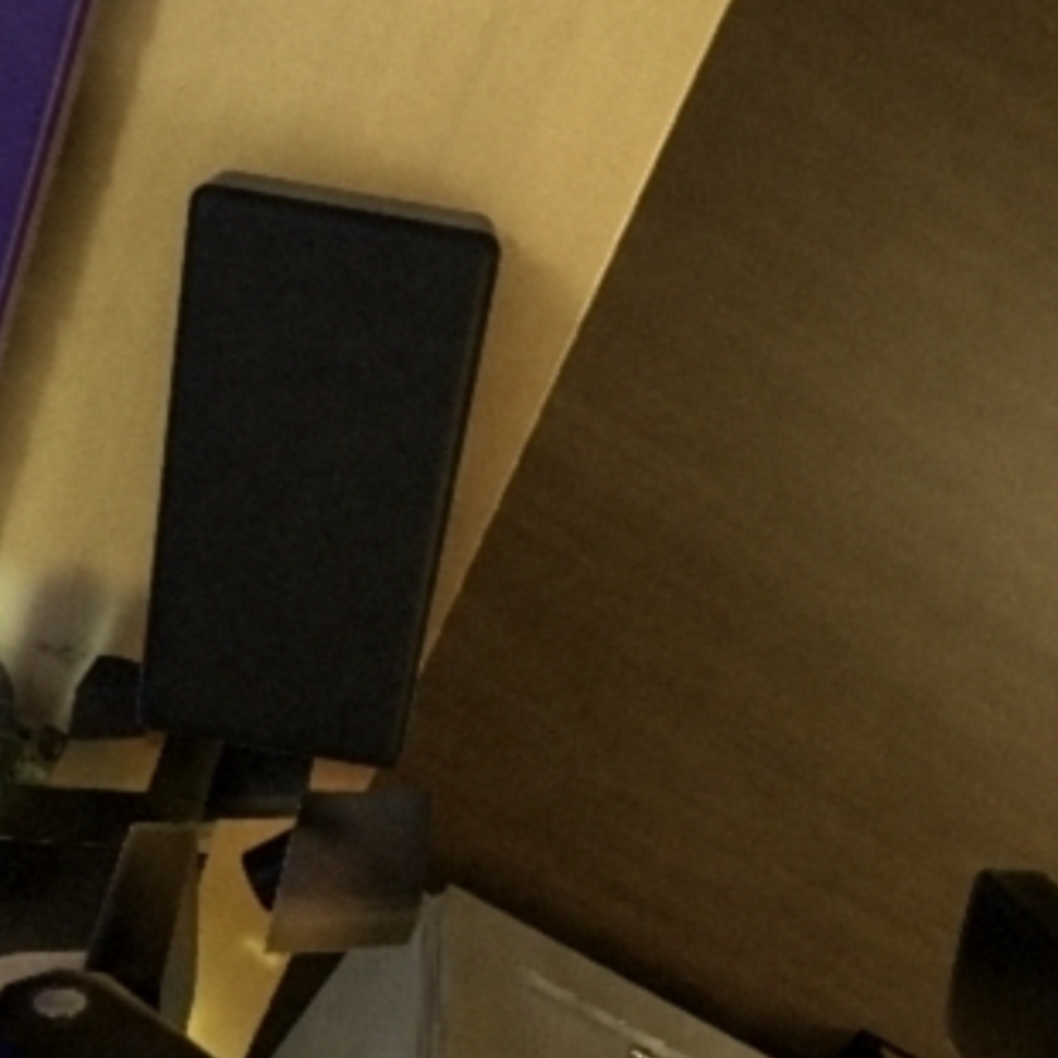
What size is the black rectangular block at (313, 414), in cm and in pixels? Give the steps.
True size ≈ 14.5 cm
Edge pixels: (258, 746), (351, 191)
Size in the image = √((351 - 258)² + (746 - 191)²) = 563 px
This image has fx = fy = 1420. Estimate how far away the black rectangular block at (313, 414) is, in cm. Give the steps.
Depth = focal length · true size / size in the image = 1420 · 14.5 / 563 = 36.6 cm
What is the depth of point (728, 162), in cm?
104.0
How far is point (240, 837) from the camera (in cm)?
46.0
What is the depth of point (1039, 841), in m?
1.26
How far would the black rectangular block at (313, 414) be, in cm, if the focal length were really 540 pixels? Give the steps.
Depth = focal length · true size / size in the image = 540 · 14.5 / 563 = 13.9 cm
